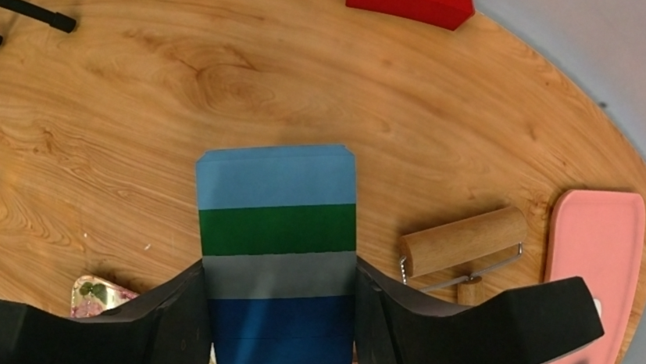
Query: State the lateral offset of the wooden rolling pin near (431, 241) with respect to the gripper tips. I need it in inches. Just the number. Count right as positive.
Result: 4.1
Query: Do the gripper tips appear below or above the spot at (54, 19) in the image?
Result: below
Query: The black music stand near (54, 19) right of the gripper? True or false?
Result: false
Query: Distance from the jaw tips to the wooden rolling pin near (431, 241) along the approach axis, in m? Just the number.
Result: 0.031
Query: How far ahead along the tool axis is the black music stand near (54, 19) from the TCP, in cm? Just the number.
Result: 17.7
